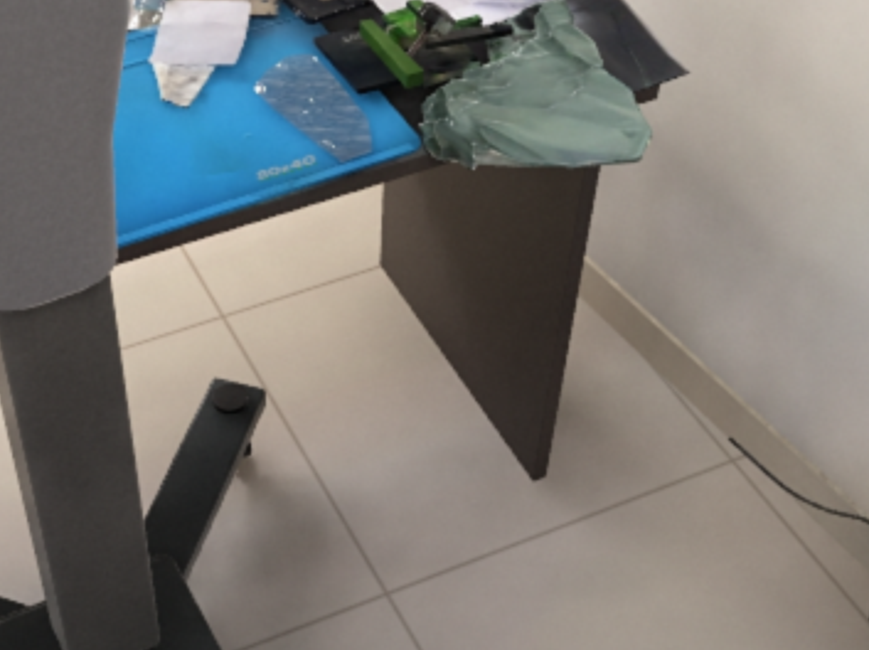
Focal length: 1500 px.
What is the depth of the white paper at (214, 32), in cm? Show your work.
Actual size ≈ 11.1 cm
Edges: (157, 32), (245, 32)
Apparent size = 245 - 157 = 88 px
Distance from the camera = focal length × actual size / apparent size = 1500 × 11.1 / 88 = 189.2 cm
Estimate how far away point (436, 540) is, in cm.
230.0
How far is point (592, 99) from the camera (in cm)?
174.3
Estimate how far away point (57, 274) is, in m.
1.402
